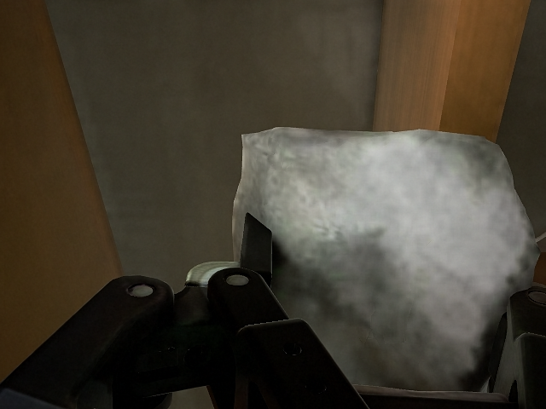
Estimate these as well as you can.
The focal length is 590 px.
Seen from the camera, the spot at pixel <18, 63> lies at a depth of 17.2cm.
The distance between the lens and the spot at pixel <71, 54> is 40.1cm.
Relative to the camera, the spot at pixel <311, 401> sits at a depth of 8.0cm.
The camera is separated from the spot at pixel <513, 31> by 20.5cm.
When the spot at pixel <47, 26> and the spot at pixel <366, 99> are compared by camera distance, the farther is the spot at pixel <366, 99>.
